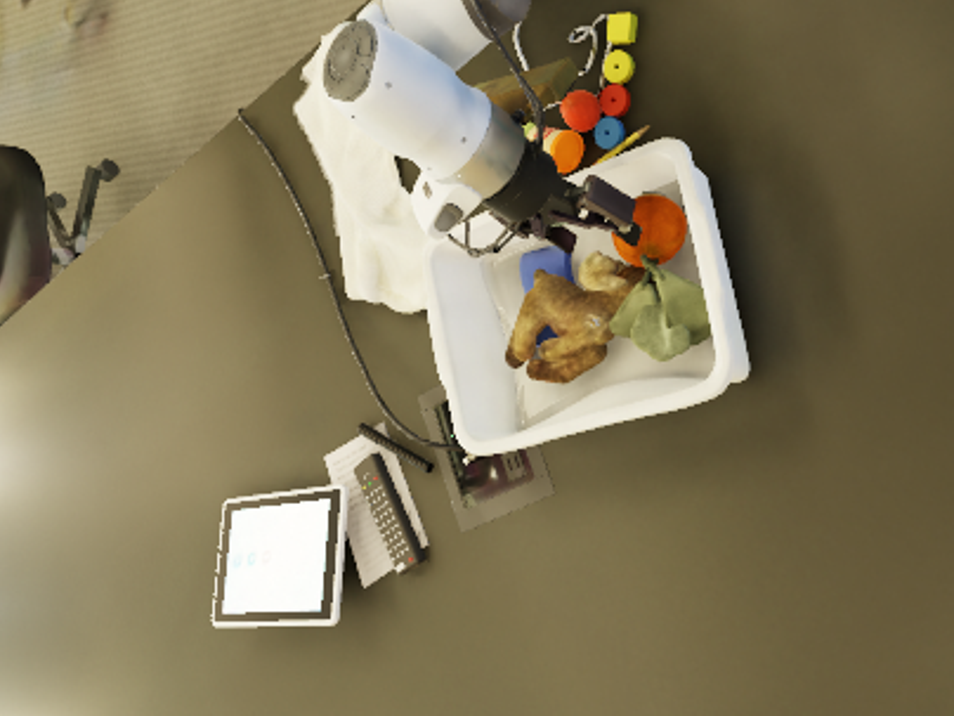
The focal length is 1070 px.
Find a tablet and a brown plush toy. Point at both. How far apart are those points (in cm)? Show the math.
Tablet: pixel (272, 547), depth ≈ 154.1 cm
Brown plush toy: pixel (603, 289), depth ≈ 116.4 cm
Difference in the image plane ≈ 54.2 cm
Depth difference = 154.1 − 116.4 = 37.7 cm
Straight-line distance = √(difference in the image plane² + depth difference²) = √(54.2² + 37.7²) = 66.0 cm
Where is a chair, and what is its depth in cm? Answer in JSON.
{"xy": [12, 223], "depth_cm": 260.2}
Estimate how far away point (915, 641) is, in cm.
103.9
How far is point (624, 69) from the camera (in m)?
1.197
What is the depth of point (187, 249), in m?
1.720
